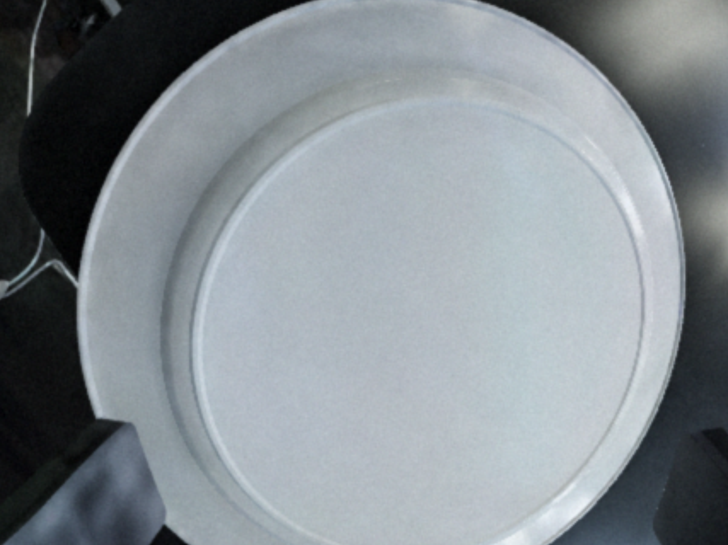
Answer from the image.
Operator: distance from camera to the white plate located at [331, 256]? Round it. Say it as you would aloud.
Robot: nine centimetres
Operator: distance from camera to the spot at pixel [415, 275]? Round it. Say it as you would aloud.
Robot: ten centimetres
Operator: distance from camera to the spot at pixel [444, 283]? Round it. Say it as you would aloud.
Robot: ten centimetres
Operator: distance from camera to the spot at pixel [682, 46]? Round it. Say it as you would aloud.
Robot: twelve centimetres
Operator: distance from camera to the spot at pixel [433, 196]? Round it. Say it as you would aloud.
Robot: ten centimetres
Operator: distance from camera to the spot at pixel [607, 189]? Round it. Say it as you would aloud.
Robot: eleven centimetres
